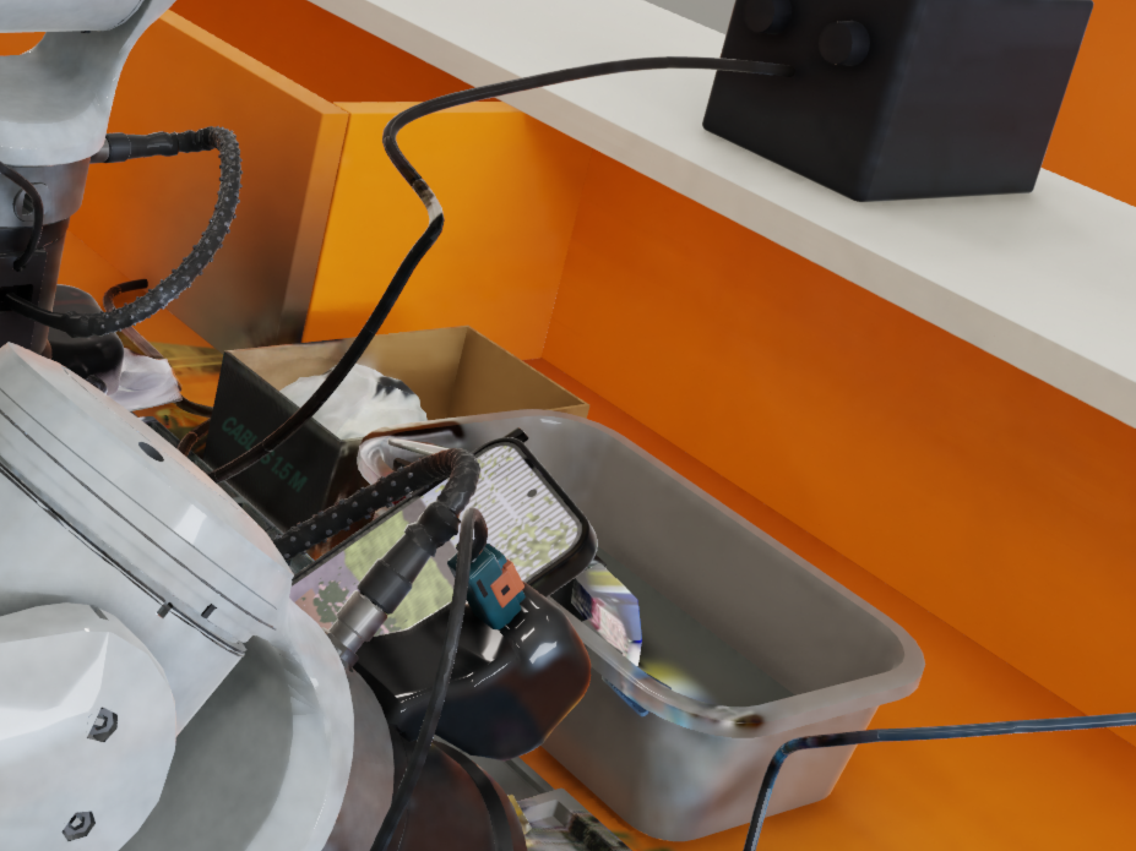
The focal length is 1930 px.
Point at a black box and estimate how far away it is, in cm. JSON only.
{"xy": [908, 93], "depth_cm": 91.9}
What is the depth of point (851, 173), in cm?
93.0
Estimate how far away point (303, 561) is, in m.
0.82
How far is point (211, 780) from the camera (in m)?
0.41
